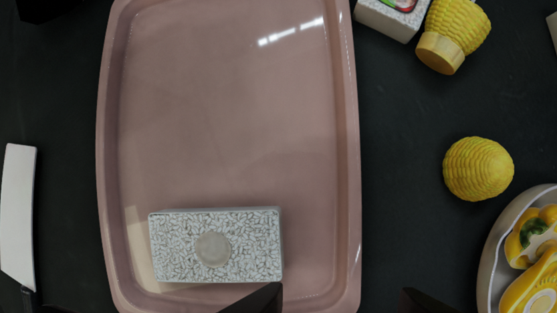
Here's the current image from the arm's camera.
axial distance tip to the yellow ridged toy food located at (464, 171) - 5.7 centimetres.
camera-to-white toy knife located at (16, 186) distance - 15.5 centimetres.
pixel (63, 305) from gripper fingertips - 20.8 centimetres.
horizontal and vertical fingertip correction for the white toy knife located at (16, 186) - Left 22.7 centimetres; up 3.4 centimetres.
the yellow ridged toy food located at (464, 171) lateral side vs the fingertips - Right.
